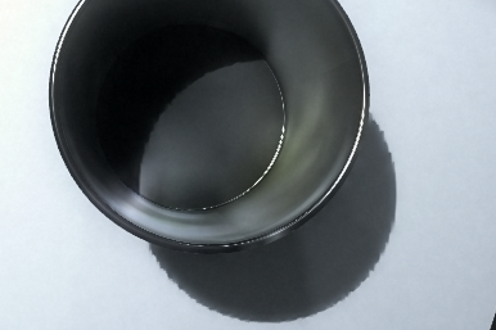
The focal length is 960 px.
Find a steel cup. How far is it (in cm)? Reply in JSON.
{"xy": [230, 156], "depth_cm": 27.4}
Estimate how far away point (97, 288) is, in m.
0.270
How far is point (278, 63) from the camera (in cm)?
27.3
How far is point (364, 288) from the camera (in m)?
0.274
